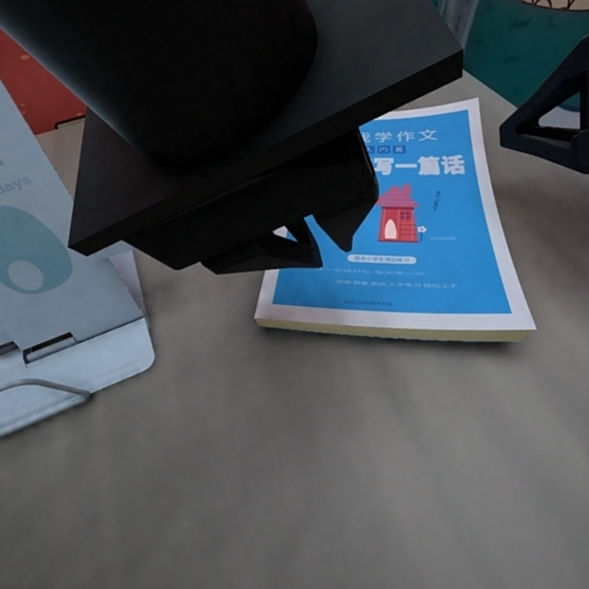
What's the depth of the spot at x=332, y=555 in this frame (m)?
Answer:
0.161 m
The spot at x=97, y=72 vs the spot at x=393, y=231, which is nearer the lens?
Answer:
The spot at x=97, y=72
Which is further off, the spot at x=217, y=420 or the spot at x=410, y=76?
Answer:
The spot at x=217, y=420
what depth is the spot at x=448, y=154 at
Use m.
Answer:
0.276 m
I want to know how far the spot at x=410, y=76 is from the spot at x=485, y=562. Use m.
Answer:
0.196 m
Is the spot at x=485, y=562 more than 0.1 m from where the picture was taken? Write 1 for yes and 0 for no.
Answer:
1
Between the spot at x=448, y=154 and the spot at x=393, y=231, how far is it (m)?
Answer:
0.094 m
